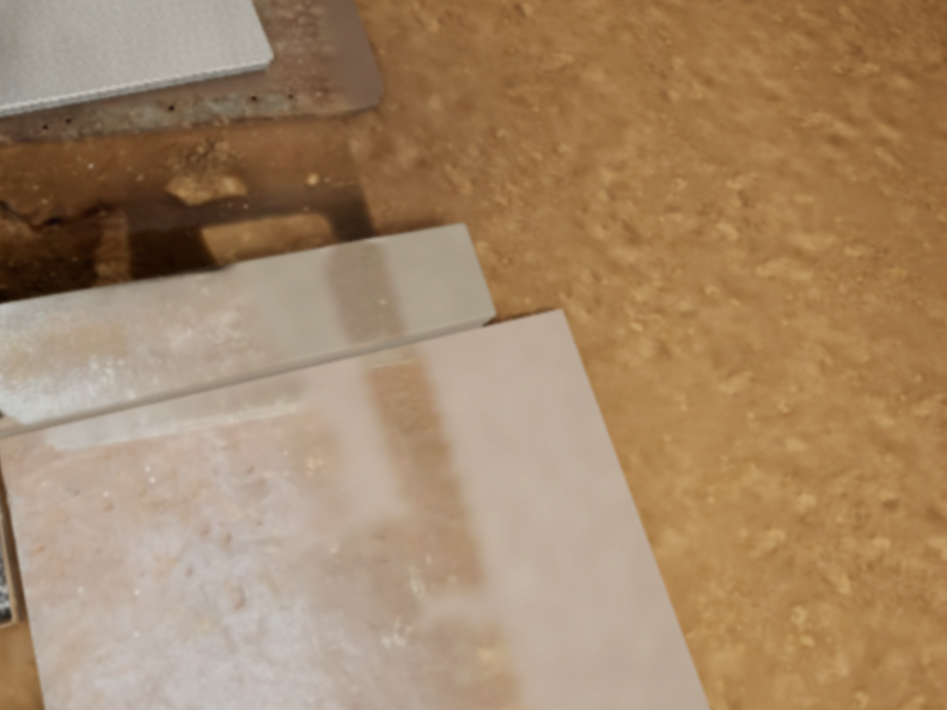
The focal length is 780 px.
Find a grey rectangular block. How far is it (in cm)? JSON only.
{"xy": [152, 322], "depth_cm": 74.7}
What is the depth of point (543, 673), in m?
0.78
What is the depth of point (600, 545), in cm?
84.1
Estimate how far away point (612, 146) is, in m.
1.04
